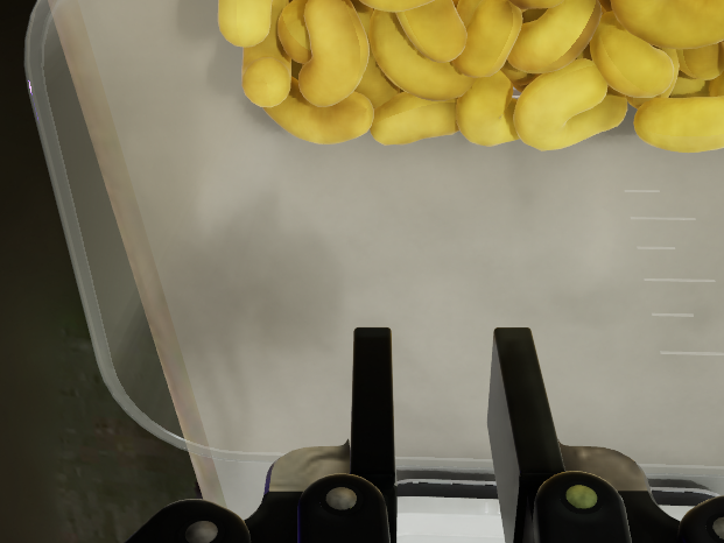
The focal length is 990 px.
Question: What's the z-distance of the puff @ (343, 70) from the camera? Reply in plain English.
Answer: The puff @ (343, 70) sits about 25.2 centimetres away.

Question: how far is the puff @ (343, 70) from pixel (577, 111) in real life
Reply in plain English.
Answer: About 6.2 centimetres.

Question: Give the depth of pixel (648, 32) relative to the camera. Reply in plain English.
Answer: Its depth is about 24.6 centimetres.

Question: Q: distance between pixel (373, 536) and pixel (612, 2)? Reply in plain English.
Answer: It comes to 16.6 centimetres.

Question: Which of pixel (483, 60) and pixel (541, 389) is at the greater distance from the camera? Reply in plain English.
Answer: Pixel (483, 60) lies farther out.

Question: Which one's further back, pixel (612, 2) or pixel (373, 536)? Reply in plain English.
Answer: Pixel (612, 2) is more distant.

